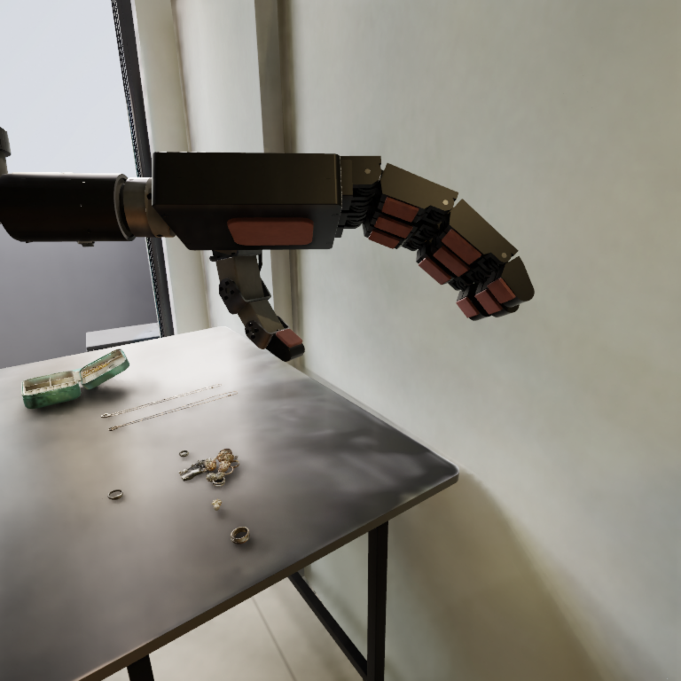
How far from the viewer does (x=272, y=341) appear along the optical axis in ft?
1.371

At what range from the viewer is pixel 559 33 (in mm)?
437

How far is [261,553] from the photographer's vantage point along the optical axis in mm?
503

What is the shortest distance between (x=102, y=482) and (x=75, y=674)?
0.284 m

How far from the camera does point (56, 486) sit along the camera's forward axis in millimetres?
622

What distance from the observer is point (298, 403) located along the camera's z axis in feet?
2.786

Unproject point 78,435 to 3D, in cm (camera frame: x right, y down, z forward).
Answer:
(-44.0, 16.0, 74.9)

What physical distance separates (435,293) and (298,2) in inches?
24.06

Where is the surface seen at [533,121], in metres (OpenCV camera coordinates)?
(0.206, -0.234, 0.475)

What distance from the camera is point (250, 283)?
43.2 cm

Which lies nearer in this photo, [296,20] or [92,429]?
[92,429]

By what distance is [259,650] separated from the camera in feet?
3.746

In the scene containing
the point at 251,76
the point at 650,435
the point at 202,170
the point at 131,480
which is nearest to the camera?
the point at 202,170

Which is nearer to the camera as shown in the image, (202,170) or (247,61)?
(202,170)

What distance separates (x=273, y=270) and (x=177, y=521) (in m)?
0.613

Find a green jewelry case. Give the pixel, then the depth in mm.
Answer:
(38, 395), 836 mm

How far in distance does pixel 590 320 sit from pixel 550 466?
0.619 feet

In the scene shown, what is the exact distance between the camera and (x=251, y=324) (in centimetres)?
41.7
